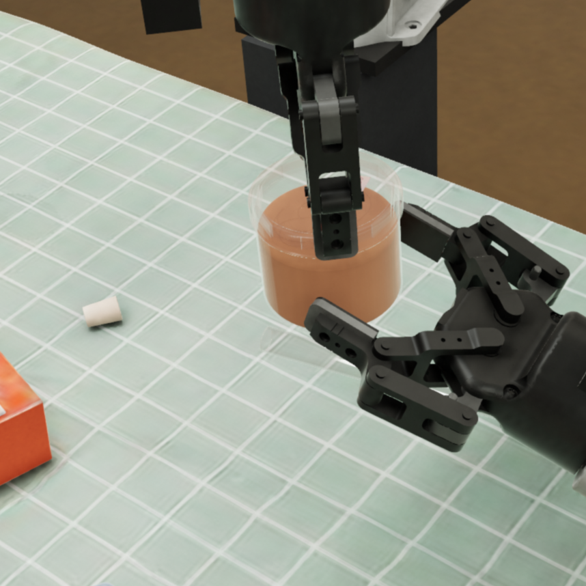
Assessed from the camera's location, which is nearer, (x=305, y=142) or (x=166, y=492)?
(x=305, y=142)

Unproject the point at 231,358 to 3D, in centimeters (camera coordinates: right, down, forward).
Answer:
(-4.5, 4.8, 102.9)

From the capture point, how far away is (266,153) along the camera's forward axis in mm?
1229

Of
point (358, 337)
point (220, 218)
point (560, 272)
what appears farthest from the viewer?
point (220, 218)

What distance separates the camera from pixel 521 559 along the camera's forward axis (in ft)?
2.85

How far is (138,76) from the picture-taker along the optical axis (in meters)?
1.34

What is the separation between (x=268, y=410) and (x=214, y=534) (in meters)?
0.12

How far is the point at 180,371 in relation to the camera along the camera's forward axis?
1.02 meters

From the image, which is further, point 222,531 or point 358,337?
point 222,531

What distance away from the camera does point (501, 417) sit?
72.1 cm

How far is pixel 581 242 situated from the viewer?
1103 mm

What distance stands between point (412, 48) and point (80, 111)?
335 millimetres

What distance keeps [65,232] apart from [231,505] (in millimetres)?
341

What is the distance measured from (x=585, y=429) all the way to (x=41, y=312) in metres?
0.52

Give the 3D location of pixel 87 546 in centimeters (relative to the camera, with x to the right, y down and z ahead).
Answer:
(-13.3, 16.4, 90.1)

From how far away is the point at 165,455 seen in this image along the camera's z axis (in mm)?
958

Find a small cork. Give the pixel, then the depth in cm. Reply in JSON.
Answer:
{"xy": [108, 305], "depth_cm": 105.7}

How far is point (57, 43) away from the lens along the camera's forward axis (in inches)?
55.27
